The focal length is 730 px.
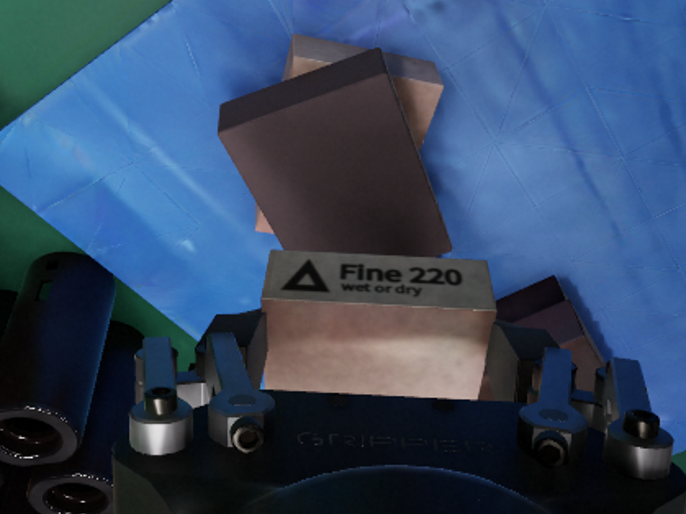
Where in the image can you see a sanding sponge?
(315, 136)

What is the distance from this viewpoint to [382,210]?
12.91 inches

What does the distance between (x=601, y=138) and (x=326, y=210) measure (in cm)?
15.1

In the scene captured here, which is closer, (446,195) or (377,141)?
(377,141)

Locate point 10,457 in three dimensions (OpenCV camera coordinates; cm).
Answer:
(-15.6, 9.4, 33.8)

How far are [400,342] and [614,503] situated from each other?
109 mm

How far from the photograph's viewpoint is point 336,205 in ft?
1.063

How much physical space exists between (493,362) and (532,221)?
8.48 inches

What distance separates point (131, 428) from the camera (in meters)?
0.115

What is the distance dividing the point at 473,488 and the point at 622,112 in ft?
1.036

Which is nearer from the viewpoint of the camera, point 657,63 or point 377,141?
point 377,141

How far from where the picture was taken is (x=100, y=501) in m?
0.378

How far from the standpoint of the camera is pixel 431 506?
0.269 feet

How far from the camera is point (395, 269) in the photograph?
21.9cm

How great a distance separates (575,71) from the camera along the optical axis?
345mm

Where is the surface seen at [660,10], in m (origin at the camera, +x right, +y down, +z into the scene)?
(0.142, -0.110, 0.329)

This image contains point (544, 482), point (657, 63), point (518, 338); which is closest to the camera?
point (544, 482)

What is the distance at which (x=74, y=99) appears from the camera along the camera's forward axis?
33.2 cm
